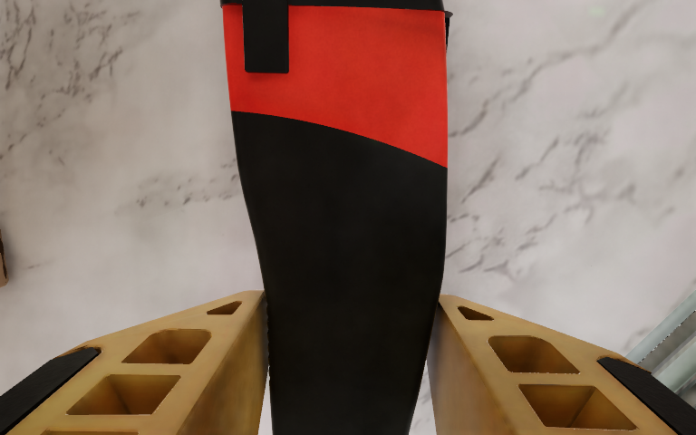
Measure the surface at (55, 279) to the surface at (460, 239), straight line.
139 millimeters
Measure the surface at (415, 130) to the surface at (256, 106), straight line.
28 millimeters
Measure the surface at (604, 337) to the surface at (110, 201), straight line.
167 millimeters
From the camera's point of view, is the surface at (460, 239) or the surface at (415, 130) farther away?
the surface at (460, 239)
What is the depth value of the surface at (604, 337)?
121 millimeters
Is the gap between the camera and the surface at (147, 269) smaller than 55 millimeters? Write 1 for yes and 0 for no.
0
